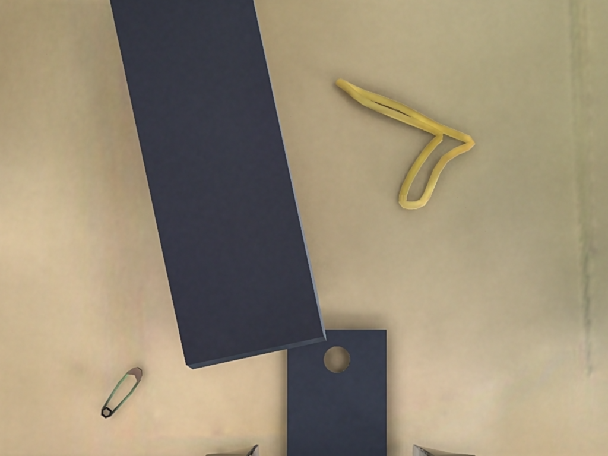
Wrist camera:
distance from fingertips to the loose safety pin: 6.9 cm
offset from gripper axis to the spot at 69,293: 8.5 cm to the left; 4.9 cm up
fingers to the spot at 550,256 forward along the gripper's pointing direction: 0.9 cm
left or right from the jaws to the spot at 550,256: right
